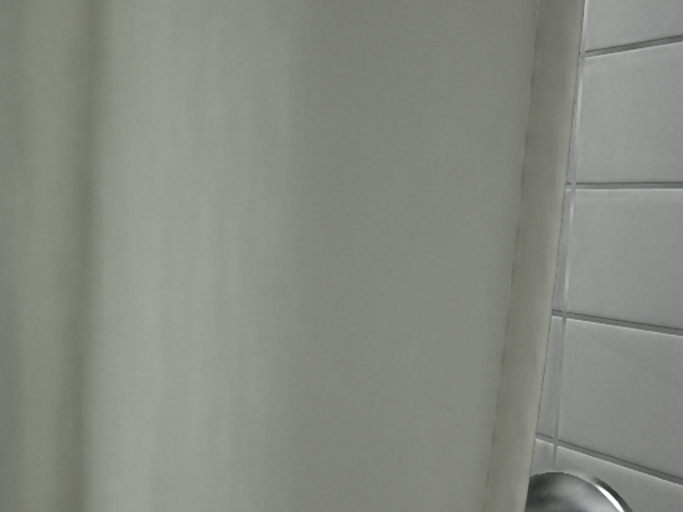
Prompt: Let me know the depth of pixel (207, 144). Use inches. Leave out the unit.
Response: 9.0

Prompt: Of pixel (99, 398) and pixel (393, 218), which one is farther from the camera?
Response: pixel (99, 398)

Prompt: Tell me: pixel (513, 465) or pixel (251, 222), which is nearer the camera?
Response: pixel (513, 465)

